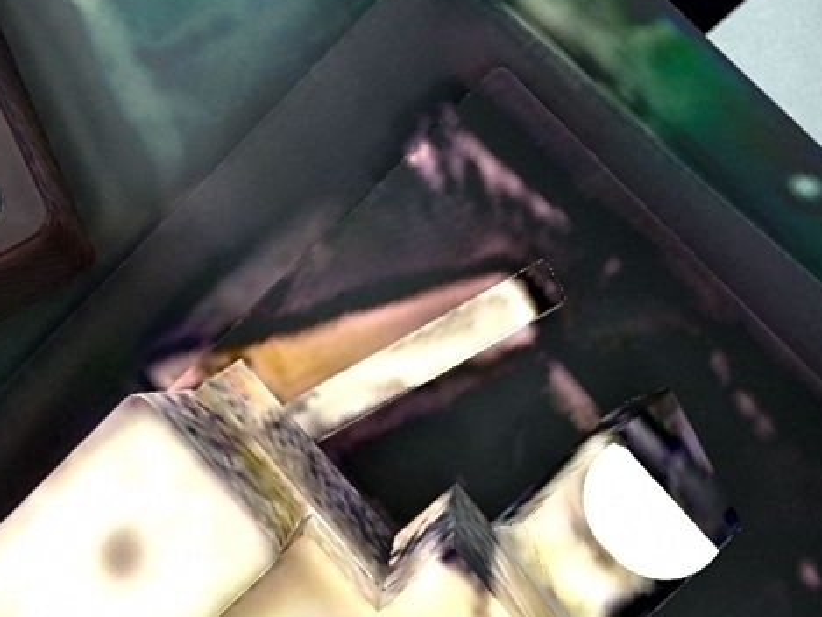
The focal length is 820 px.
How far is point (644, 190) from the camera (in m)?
0.230
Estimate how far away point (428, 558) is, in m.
0.157
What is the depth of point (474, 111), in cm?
22.4
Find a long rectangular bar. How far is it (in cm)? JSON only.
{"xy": [458, 344], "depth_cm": 20.0}
